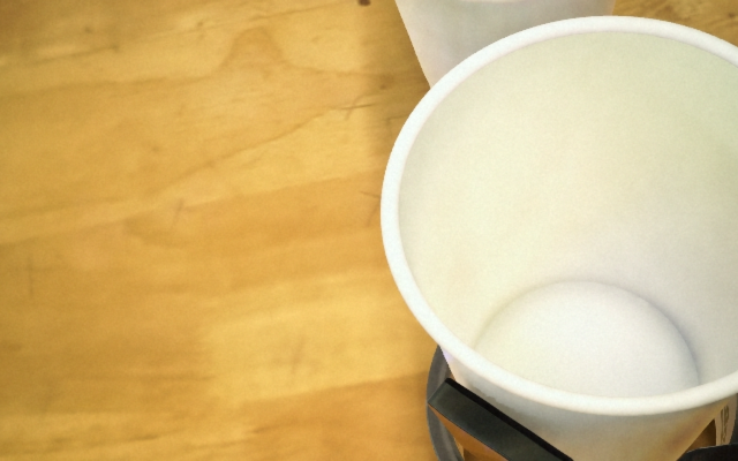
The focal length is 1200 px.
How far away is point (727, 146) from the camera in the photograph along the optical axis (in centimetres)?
26.3

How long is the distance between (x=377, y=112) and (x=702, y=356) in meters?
0.170

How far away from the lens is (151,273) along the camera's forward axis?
424mm

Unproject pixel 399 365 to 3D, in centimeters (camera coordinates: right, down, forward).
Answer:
(1.0, 4.5, 39.8)

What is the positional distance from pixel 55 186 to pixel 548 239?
0.209 metres

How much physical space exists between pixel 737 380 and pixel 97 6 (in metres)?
0.336

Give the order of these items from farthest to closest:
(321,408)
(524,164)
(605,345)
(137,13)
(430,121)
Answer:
(137,13), (321,408), (605,345), (524,164), (430,121)

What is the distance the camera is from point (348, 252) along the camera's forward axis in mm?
417

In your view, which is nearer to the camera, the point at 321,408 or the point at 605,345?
the point at 605,345

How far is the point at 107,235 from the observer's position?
0.433 metres

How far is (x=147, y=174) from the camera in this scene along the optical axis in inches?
17.37

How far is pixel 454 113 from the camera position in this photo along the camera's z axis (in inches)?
10.02

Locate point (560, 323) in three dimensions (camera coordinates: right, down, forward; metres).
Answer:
(0.052, 0.025, 0.327)

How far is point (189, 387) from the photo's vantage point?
40.5 centimetres

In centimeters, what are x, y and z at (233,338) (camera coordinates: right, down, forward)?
(-4.6, 3.7, 41.0)

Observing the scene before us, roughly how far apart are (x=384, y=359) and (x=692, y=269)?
129 millimetres

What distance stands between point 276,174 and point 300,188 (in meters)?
0.011

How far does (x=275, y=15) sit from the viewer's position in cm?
46.2

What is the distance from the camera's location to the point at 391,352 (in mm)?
400

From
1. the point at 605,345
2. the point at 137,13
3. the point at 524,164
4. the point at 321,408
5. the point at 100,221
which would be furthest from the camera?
the point at 137,13

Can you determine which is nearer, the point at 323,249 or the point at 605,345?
the point at 605,345

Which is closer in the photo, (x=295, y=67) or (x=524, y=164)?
(x=524, y=164)

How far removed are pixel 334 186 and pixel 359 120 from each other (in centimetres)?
2.7
